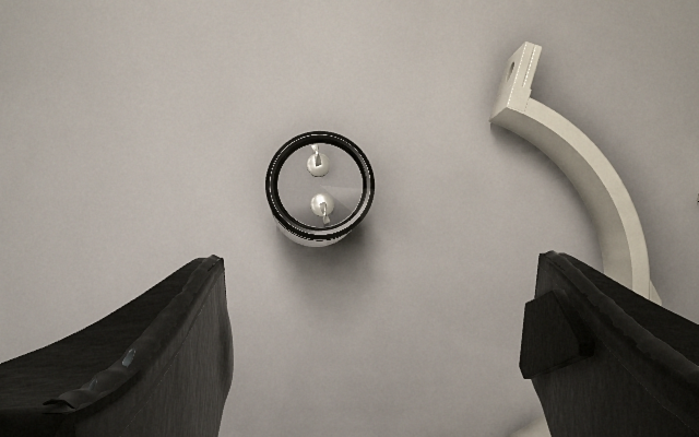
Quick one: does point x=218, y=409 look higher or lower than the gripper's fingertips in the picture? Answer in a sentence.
Point x=218, y=409 is lower in the picture.
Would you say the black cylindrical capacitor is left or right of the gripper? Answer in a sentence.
Measured against the claw, the black cylindrical capacitor lies left.
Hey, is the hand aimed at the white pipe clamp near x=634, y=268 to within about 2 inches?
nope
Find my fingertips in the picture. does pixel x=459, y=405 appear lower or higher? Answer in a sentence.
In the picture, pixel x=459, y=405 appears lower than the fingertips.
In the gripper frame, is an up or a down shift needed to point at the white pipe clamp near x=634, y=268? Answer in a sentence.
In the tool frame, the vertical direction toward the white pipe clamp near x=634, y=268 is down.
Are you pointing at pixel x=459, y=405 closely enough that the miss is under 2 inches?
nope
